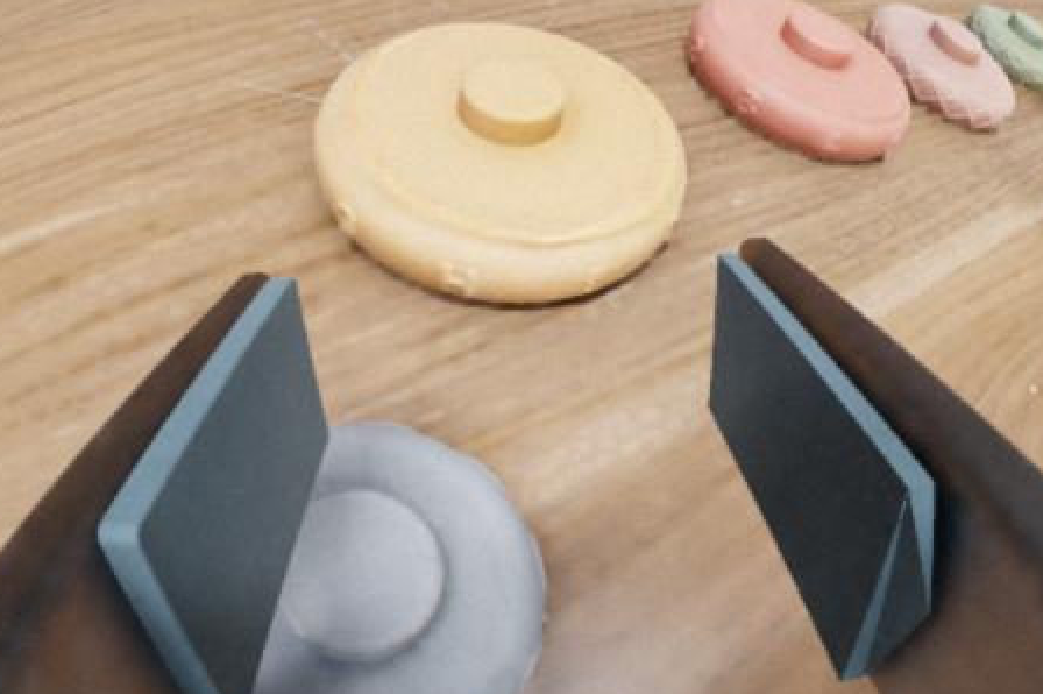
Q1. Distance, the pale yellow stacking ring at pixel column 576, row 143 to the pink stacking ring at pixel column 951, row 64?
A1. Approximately 0.189 m.

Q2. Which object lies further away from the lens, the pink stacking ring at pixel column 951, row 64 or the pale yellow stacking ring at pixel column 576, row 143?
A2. That would be the pink stacking ring.

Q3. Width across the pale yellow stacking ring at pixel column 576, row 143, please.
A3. Maybe 0.087 m.

